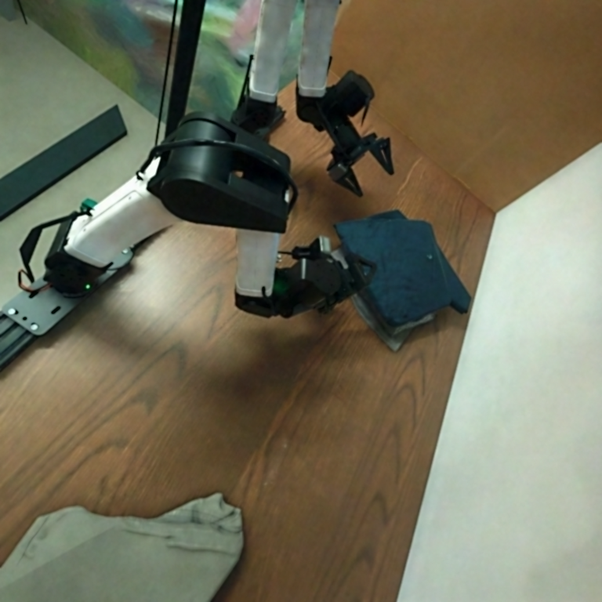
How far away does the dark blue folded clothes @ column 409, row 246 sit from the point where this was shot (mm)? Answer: 851 millimeters.
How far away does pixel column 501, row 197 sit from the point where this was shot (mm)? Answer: 1231 millimeters.
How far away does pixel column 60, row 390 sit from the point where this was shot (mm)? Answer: 545 millimeters.
